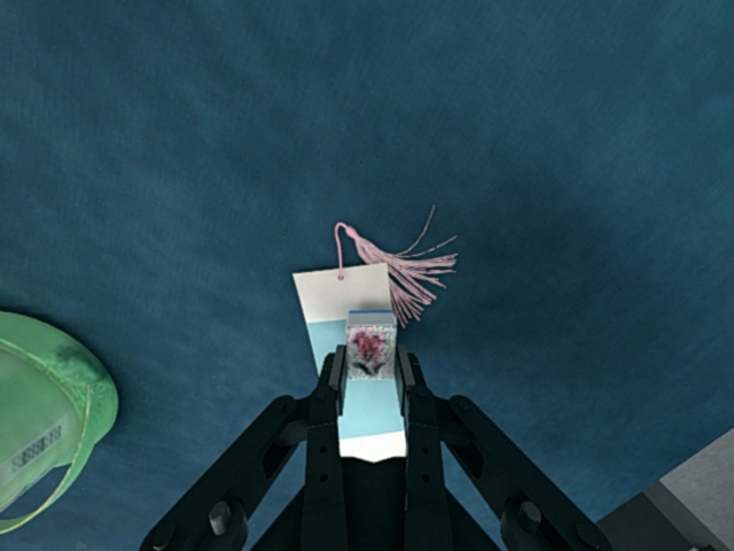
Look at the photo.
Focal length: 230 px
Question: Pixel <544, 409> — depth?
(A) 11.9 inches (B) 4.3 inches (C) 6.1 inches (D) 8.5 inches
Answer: D

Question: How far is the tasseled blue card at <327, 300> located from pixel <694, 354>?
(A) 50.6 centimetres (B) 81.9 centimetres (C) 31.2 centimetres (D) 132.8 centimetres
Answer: C

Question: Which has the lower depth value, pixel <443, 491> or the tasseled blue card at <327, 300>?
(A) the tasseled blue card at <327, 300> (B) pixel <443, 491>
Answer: B

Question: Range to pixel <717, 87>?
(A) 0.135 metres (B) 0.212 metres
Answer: A

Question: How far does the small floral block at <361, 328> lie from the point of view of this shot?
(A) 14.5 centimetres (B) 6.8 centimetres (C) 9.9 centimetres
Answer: A

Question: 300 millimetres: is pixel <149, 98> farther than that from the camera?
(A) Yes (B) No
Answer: B

